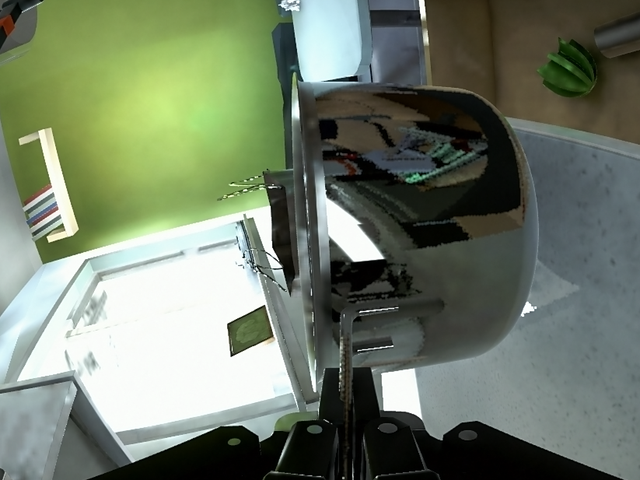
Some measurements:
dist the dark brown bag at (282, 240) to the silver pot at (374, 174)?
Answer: 893 mm.
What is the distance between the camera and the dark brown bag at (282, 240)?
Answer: 1022 mm.
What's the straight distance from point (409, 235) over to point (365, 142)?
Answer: 38 mm.
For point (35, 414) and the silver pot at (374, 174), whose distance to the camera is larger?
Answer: Point (35, 414).
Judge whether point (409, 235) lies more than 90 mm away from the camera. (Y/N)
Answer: Y.
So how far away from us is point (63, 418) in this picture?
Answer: 415 mm.
